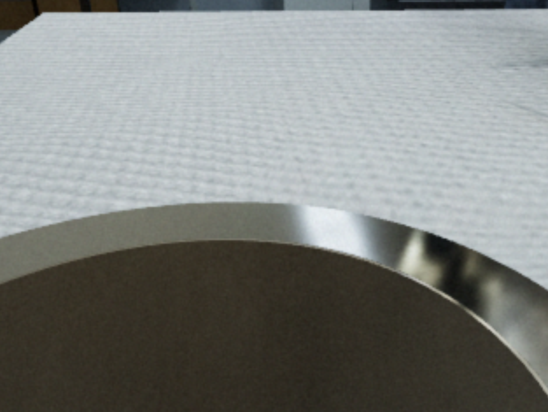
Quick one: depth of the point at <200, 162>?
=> 27.6 cm
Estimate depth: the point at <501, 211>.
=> 22.3 cm
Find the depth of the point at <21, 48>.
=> 48.4 cm
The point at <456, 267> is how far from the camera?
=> 7.8 cm
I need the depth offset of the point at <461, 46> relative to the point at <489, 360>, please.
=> 41.4 cm
